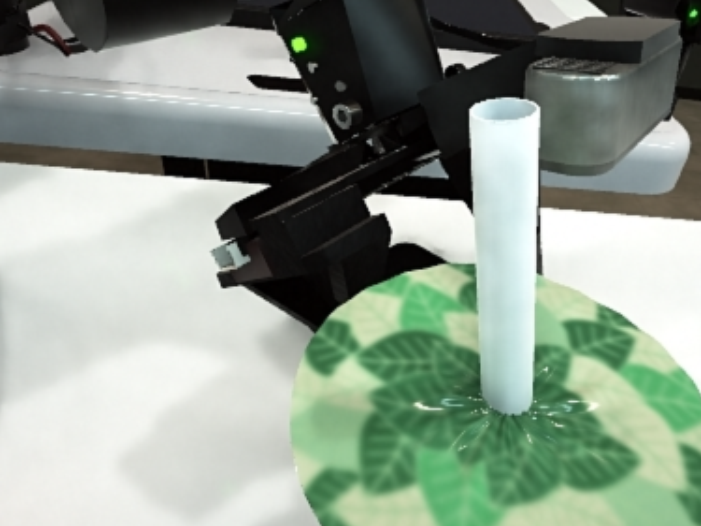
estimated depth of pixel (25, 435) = 22.0 centimetres
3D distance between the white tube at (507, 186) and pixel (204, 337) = 19.8 centimetres
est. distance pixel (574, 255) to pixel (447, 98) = 18.3 centimetres
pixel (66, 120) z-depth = 48.8 centimetres
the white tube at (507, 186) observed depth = 8.7 centimetres
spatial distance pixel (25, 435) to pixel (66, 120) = 34.6 centimetres
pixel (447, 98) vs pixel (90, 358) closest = Pixel (447, 98)
